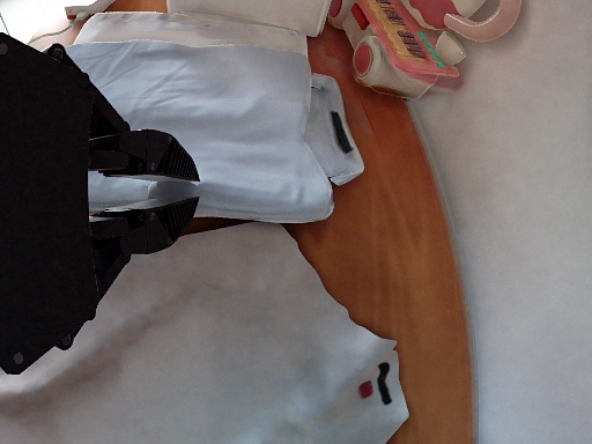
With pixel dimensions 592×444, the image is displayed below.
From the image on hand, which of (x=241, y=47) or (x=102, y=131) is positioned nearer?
(x=102, y=131)

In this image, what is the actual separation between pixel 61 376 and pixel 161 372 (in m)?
0.09

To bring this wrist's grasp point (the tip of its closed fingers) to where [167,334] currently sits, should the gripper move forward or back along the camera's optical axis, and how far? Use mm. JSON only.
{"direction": "forward", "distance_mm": 20}

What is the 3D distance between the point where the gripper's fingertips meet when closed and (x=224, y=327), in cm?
11.8

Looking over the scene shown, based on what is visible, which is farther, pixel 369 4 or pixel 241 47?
pixel 369 4

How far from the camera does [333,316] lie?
0.798 feet

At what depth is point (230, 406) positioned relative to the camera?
19.3 centimetres

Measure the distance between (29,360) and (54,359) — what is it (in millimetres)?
193

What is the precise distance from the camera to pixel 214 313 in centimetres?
21.4

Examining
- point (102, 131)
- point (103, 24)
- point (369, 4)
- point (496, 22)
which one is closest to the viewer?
point (102, 131)

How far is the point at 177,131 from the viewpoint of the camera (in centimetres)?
21.1

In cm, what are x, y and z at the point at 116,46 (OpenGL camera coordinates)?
(-20.4, 19.8, -22.3)

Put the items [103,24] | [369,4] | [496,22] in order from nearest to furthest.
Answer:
[496,22]
[103,24]
[369,4]

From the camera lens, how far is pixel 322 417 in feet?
0.64

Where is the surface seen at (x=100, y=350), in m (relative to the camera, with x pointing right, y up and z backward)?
(-0.159, -0.104, -0.168)

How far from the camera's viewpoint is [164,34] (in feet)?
0.86

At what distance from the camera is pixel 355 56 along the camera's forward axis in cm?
32.8

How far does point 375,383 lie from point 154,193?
257 millimetres

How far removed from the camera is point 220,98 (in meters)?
0.23

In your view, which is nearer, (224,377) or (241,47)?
(224,377)

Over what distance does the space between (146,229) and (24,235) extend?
75 millimetres

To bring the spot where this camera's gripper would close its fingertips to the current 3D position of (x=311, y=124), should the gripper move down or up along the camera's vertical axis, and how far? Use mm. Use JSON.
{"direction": "up", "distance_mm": 85}

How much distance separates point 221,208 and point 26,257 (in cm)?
16.1

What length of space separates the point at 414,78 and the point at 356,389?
0.36 metres

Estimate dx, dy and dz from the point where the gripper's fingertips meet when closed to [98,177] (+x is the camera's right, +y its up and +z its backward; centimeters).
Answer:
(-7.7, 1.3, -0.1)

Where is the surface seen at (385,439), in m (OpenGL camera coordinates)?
(0.093, -0.226, -0.215)

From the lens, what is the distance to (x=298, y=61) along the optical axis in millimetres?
281
